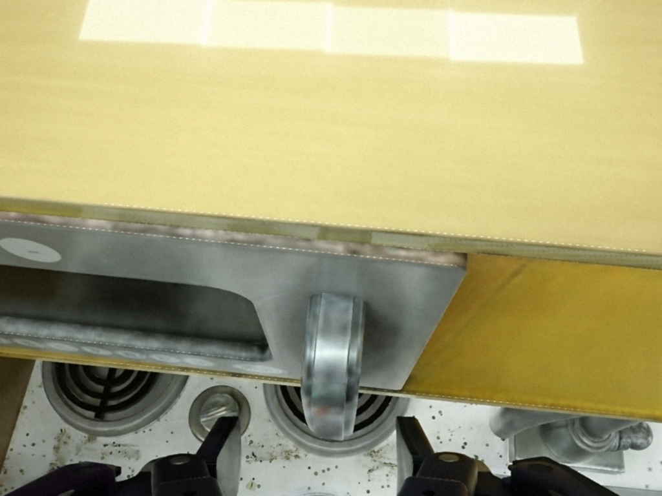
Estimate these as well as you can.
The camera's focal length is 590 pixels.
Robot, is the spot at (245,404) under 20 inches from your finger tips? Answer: Yes
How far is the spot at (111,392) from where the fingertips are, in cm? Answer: About 39.2 centimeters from the spot at (111,392).
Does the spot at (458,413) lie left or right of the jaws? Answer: Right, judging by the image.
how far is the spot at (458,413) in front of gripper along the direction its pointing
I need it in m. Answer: 0.346 meters in the pointing direction.
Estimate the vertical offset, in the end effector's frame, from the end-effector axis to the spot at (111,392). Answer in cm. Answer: It's 6.3 centimeters down in the gripper's frame.
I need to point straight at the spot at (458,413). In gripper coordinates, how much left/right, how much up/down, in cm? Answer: It's 11.8 centimeters right and 8.2 centimeters down.
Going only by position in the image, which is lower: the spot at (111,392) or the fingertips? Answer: In the image, the fingertips appear lower than the spot at (111,392).
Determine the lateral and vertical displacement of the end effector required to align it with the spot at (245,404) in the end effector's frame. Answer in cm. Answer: Go 7.2 centimeters left and 7.5 centimeters down.
